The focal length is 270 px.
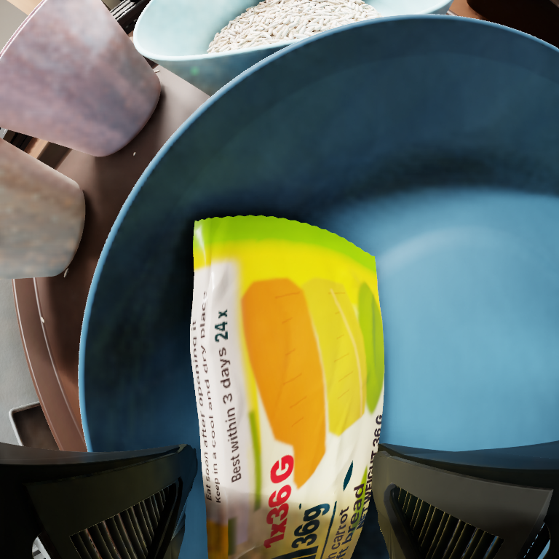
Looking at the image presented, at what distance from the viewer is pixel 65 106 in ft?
0.223

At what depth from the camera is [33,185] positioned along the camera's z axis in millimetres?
81

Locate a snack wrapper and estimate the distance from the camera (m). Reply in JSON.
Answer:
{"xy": [311, 284], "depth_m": 0.066}

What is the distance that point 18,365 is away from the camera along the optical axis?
124mm

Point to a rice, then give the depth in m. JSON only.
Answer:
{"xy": [295, 8], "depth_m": 0.081}

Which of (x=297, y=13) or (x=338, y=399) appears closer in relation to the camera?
(x=338, y=399)

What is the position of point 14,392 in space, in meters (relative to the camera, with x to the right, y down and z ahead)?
(-0.177, 0.076, 0.109)

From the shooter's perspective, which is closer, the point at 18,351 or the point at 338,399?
the point at 338,399

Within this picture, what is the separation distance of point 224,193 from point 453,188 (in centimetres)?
7.0

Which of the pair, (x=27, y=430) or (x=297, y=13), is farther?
(x=27, y=430)

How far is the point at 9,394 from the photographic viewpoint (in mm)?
105

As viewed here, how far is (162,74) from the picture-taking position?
0.383 ft

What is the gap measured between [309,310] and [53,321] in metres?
0.158

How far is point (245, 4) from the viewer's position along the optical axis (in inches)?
3.63

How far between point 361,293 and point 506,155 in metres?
0.068

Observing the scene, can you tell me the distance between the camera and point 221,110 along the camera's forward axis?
45 millimetres

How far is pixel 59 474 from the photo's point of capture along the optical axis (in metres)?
0.020

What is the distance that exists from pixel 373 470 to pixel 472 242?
0.247 feet

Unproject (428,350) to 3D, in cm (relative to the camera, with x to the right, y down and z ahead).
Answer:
(4.5, 2.2, 7.3)
